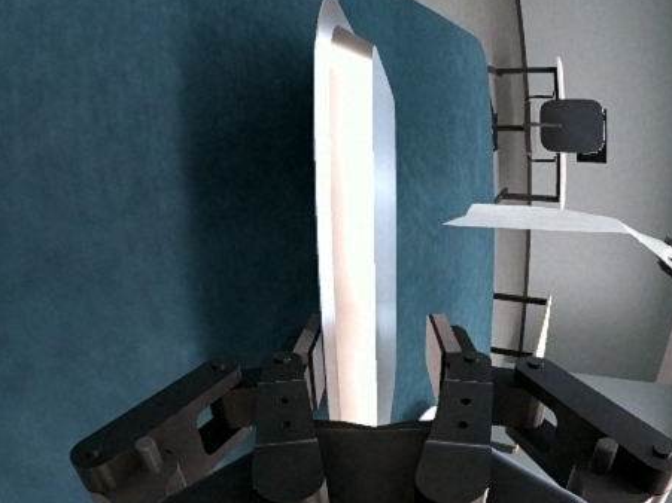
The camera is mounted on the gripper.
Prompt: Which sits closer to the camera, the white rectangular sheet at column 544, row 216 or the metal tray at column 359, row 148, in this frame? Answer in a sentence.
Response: The nearer one is the metal tray.

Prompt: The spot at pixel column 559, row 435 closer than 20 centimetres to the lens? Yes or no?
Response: yes

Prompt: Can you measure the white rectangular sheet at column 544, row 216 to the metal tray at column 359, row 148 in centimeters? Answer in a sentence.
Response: My estimate is 26.9 centimetres.

